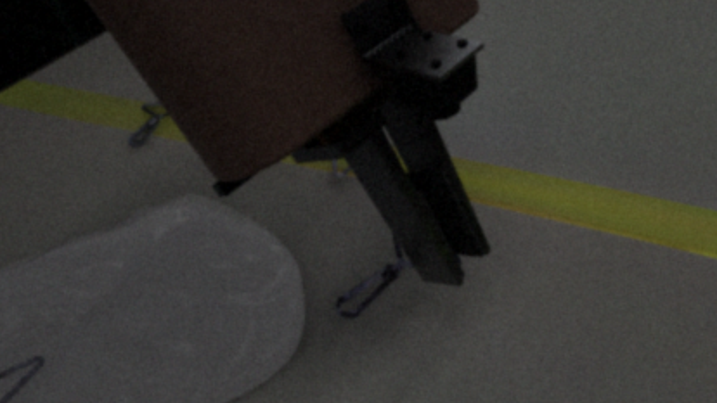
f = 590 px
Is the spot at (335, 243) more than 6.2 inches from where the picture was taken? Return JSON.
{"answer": true}
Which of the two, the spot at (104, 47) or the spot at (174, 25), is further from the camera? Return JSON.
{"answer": "spot at (104, 47)"}
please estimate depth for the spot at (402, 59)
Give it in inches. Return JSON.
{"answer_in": 8.4}
